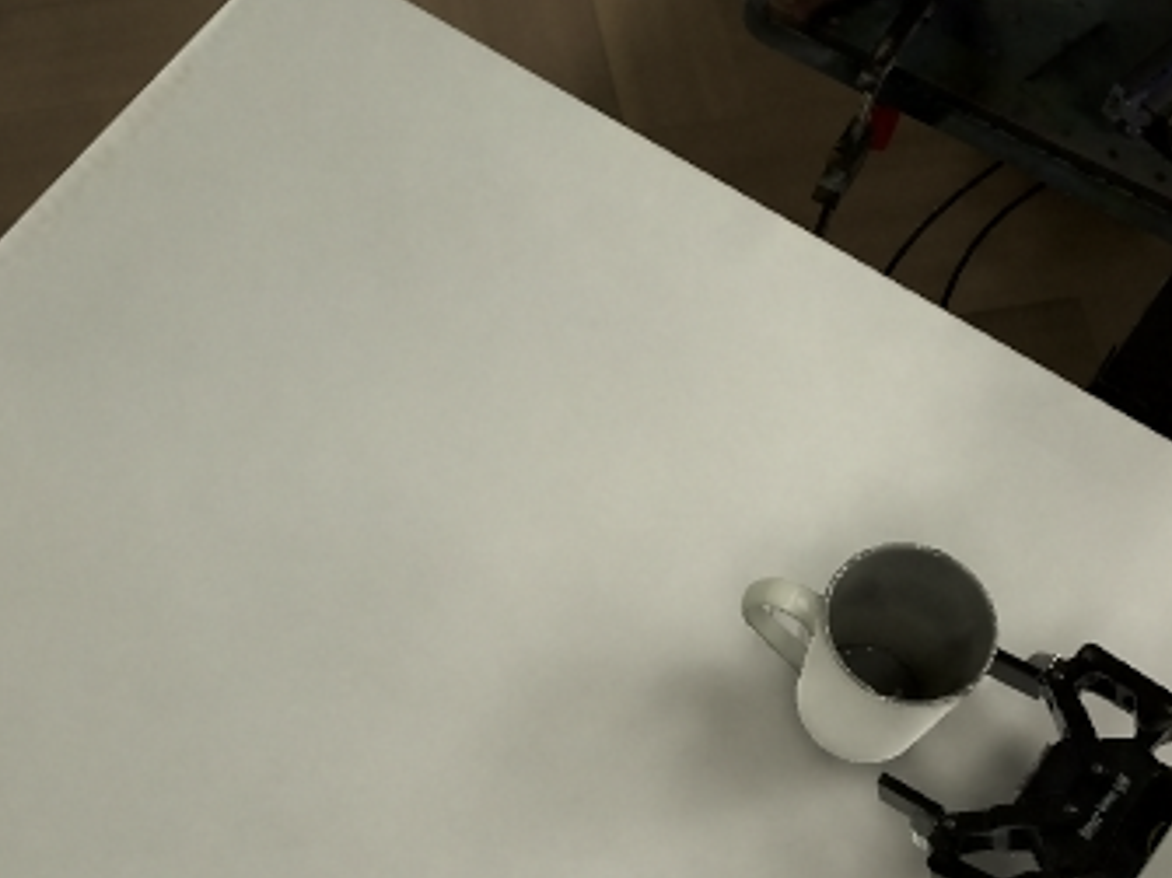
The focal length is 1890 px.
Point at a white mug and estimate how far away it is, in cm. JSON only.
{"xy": [883, 669], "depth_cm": 102.7}
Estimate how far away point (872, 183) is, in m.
2.041
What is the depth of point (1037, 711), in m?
1.028
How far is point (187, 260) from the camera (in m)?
1.155
